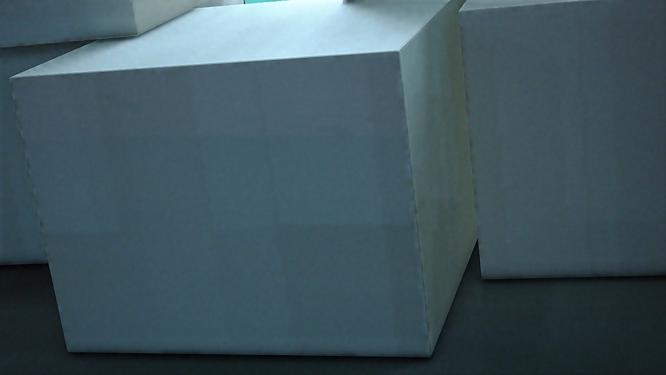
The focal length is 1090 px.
As far as I can tell, the point at 448,142 is 46cm from the camera.
The point at 450,337 has a depth from the camera of 43cm.
The range from the camera to the point at 415,229 is 40cm.
The z-distance from the camera to the point at 222,247 is 42cm.
The distance from the camera to the point at 393,368 comes out to 41cm.
From the point at 415,229 to the point at 562,19 it is 11cm.
The distance between the lens and the point at 449,54 is 47cm.
